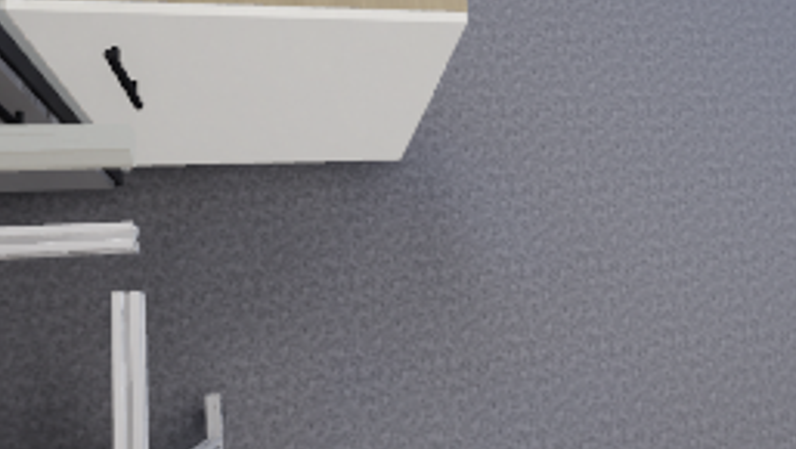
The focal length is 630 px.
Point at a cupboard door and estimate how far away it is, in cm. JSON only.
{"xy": [301, 94], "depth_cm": 83.2}
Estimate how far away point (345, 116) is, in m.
0.92
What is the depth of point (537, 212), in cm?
120.2
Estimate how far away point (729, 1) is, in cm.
139.2
